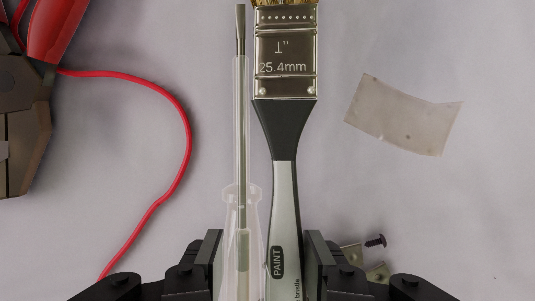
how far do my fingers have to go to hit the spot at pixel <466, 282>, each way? Right by 11.2 cm, then down by 3.2 cm, then forward by 3.1 cm.
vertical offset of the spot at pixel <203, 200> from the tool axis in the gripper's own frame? Up by 1.6 cm.
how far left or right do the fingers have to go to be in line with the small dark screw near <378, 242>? Right by 6.0 cm.
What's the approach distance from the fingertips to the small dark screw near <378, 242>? 2.6 cm.
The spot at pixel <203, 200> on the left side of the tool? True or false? True.
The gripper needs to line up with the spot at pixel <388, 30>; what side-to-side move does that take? Right by 6.3 cm.
